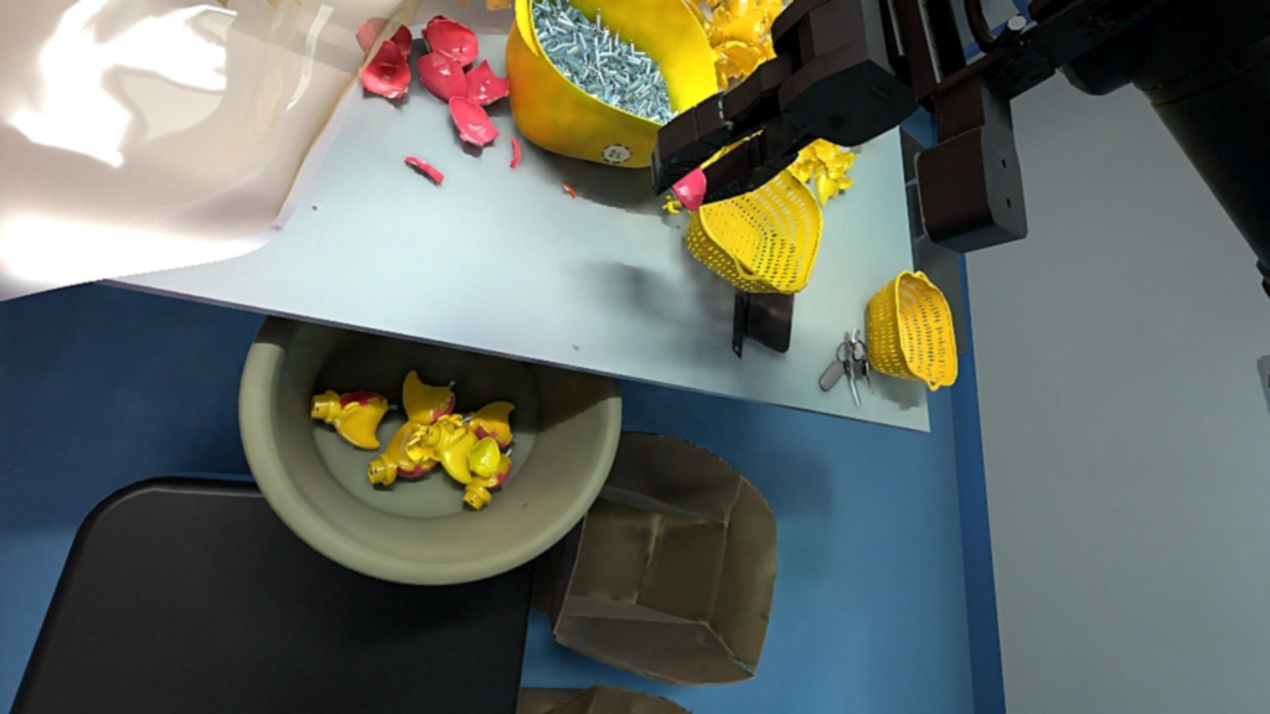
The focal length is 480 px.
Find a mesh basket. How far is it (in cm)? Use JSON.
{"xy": [886, 334], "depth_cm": 72.8}
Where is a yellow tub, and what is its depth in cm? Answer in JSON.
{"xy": [584, 129], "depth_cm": 44.4}
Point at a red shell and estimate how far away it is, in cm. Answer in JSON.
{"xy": [478, 125], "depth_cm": 45.2}
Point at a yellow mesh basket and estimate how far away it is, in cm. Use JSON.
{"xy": [731, 267], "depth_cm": 54.5}
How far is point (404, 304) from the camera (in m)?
0.39
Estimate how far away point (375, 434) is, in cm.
53.2
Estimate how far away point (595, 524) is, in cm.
125.6
